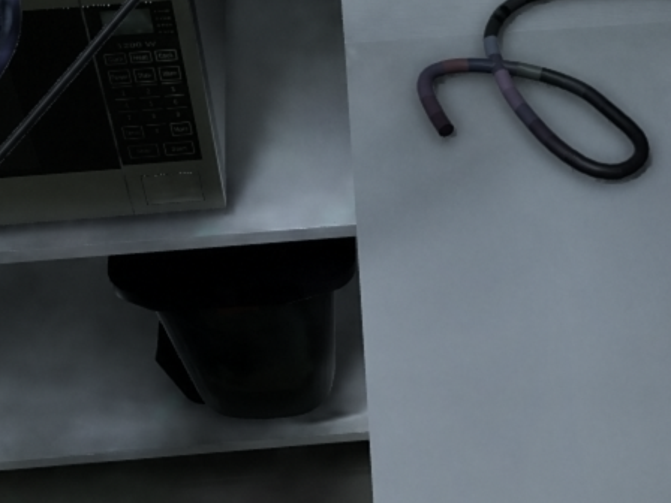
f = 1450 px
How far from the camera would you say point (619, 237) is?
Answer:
2.5 feet.
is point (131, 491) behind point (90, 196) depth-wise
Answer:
Yes.
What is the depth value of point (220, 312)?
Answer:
5.0 feet.
